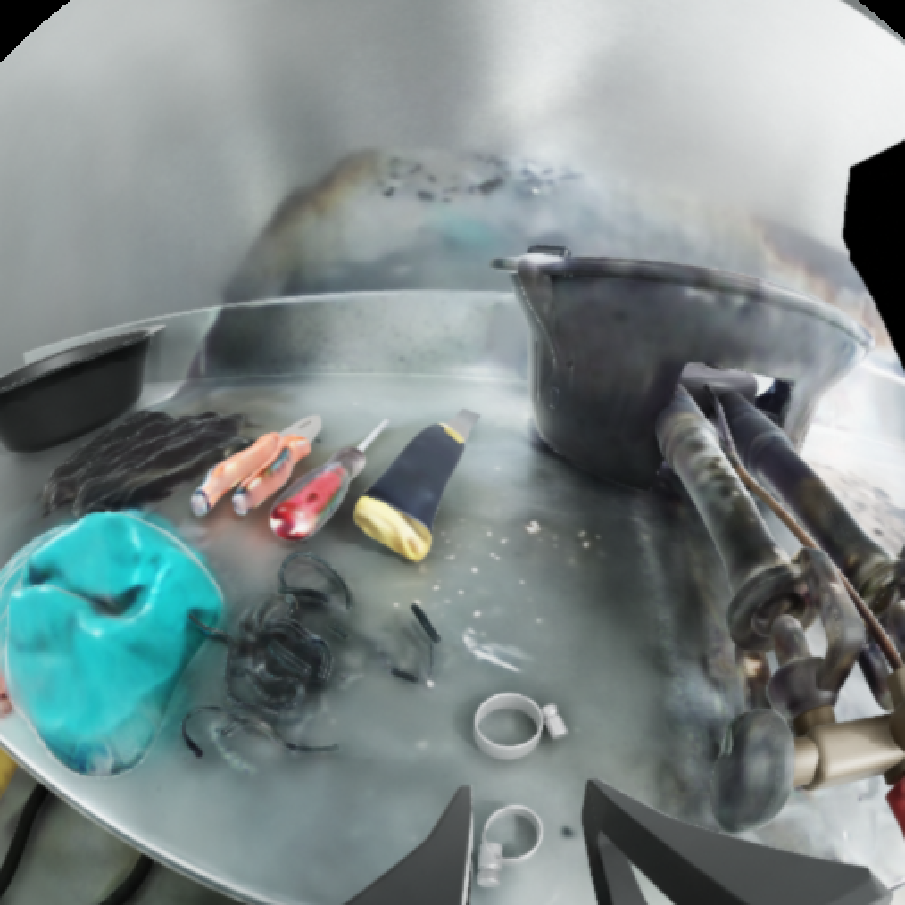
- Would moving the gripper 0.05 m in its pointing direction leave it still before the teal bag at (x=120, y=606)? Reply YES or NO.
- YES
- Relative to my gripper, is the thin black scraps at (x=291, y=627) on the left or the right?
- Left.
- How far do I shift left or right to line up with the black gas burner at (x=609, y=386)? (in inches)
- Roughly 3.3 in right for the black gas burner at (x=609, y=386).
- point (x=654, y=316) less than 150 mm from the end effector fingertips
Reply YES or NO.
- NO
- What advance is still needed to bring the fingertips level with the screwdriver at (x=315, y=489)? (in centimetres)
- 15.9 cm along the approach axis.
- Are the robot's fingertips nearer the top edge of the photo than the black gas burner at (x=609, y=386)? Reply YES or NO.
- NO.
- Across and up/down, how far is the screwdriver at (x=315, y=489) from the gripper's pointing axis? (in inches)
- To center the screwdriver at (x=315, y=489) on the tool axis, the gripper moves 4.0 in left and 2.9 in up.
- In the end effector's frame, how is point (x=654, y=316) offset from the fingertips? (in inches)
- Using the gripper's own axes, the move from the fingertips to point (x=654, y=316) is 3.9 in right, 7.1 in up and 6.1 in forward.
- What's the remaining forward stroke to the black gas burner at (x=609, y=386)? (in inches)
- Approx. 8.2 in.
